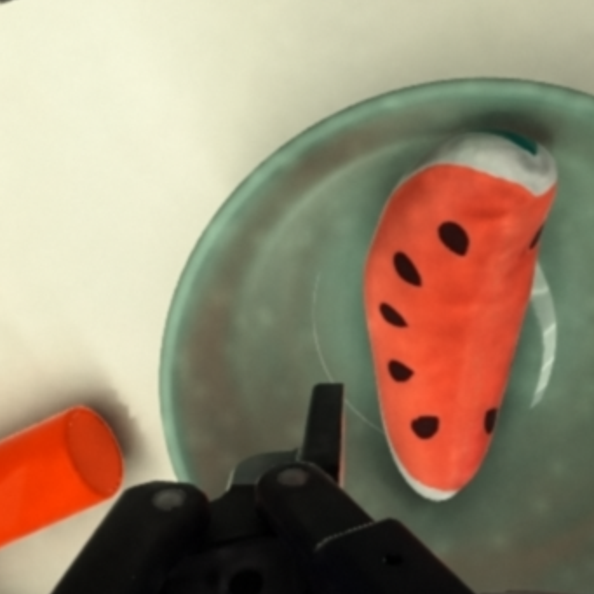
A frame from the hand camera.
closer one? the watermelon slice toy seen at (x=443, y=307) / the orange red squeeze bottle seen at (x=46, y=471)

It's the watermelon slice toy.

